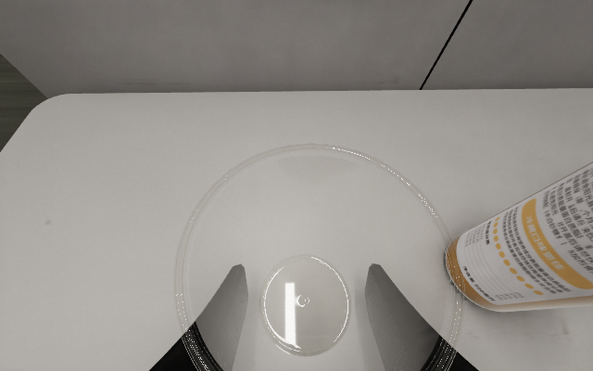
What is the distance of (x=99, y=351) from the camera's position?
0.451 ft

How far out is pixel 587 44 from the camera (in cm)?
22.5

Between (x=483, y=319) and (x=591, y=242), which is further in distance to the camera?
(x=483, y=319)

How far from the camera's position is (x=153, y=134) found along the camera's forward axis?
0.724ft

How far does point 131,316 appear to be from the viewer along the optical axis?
0.15 meters

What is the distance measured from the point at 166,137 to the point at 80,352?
0.16 m

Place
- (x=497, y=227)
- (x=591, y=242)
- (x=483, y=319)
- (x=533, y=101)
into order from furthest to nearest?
(x=533, y=101) → (x=483, y=319) → (x=497, y=227) → (x=591, y=242)

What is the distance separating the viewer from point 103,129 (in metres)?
0.22

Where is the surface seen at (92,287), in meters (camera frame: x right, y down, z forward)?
(-0.132, 0.066, 0.154)

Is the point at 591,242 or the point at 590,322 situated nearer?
the point at 591,242

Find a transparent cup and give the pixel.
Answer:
(320, 241)

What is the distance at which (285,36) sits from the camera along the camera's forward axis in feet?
0.69

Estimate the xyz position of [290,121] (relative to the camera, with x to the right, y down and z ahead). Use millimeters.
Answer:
(-6, -63, 233)

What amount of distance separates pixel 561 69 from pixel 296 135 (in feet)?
0.94

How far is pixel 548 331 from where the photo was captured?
0.15m

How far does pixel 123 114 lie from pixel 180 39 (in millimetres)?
92

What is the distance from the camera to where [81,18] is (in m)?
0.19

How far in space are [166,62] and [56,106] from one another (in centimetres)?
12.0
